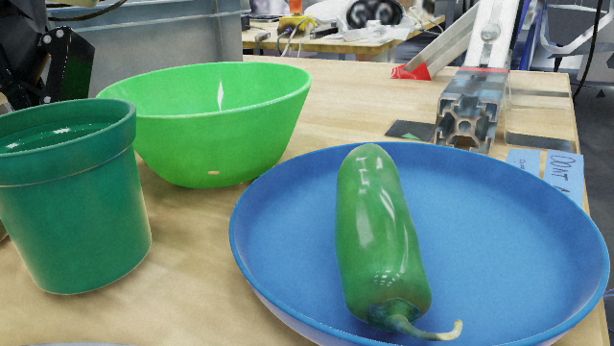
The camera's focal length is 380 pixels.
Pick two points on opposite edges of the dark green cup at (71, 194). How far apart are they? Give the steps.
Physical size ≈ 10.2 cm
Opposite edges: (60, 102), (83, 293)
Apparent size = √((83 − 60)² + (293 − 102)²) = 192 px
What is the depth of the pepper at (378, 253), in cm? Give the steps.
Physical size ≈ 3.6 cm
Opposite edges: (338, 271), (418, 237)
Apparent size = √((418 − 338)² + (271 − 237)²) = 87 px
Depth = focal length × physical size / apparent size = 380 × 3.6 / 87 = 15.7 cm
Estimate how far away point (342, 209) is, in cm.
18.5
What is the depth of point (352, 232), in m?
0.17
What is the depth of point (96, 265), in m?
0.18
